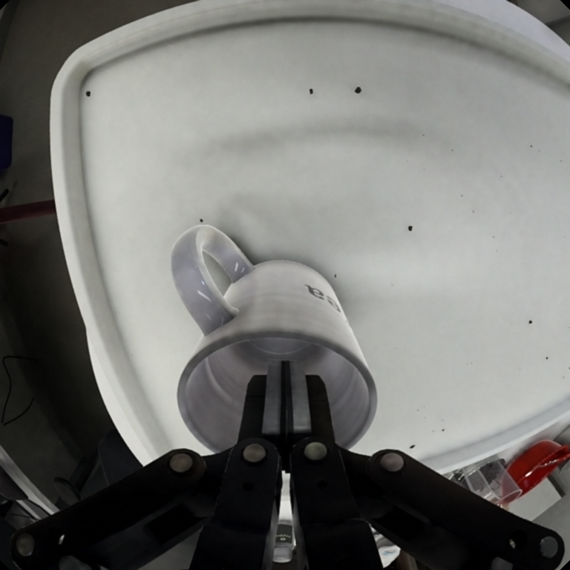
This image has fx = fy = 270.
Depth-wise, how much farther is the surface at (566, 401) than the surface at (443, 281)? In cm, please. -> 5.4cm
Give me the range from the camera to the surface at (366, 292). In cm, please. -> 18.3cm
Tell me: the surface at (70, 341) or the surface at (105, 323), which is nearer the camera? -> The surface at (105, 323)
Which has the larger depth value, the surface at (150, 305) or the surface at (54, 333)? -> The surface at (54, 333)
